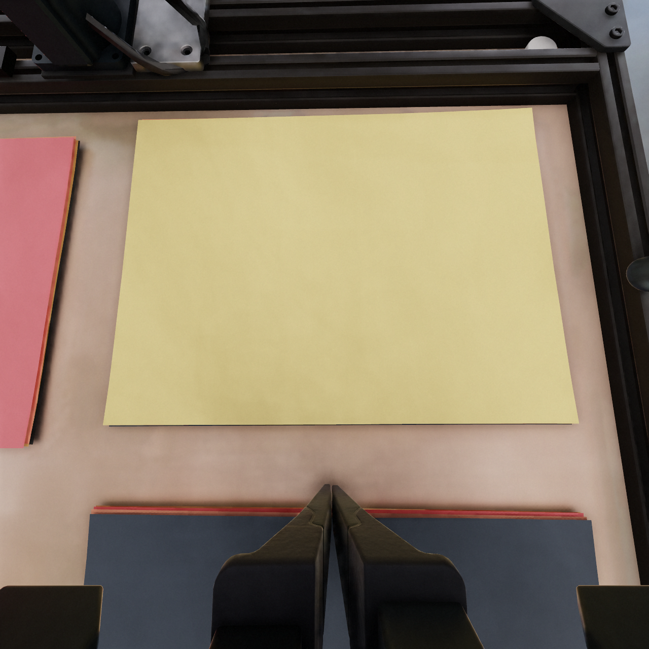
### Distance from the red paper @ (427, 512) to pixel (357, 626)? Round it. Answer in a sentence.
My estimate is 8 centimetres.

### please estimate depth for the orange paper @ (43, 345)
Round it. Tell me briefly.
About 14 centimetres from the camera.

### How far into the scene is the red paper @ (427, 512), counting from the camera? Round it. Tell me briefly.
Close to 12 centimetres.

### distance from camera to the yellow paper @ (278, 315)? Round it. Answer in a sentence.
I'd estimate 14 centimetres.

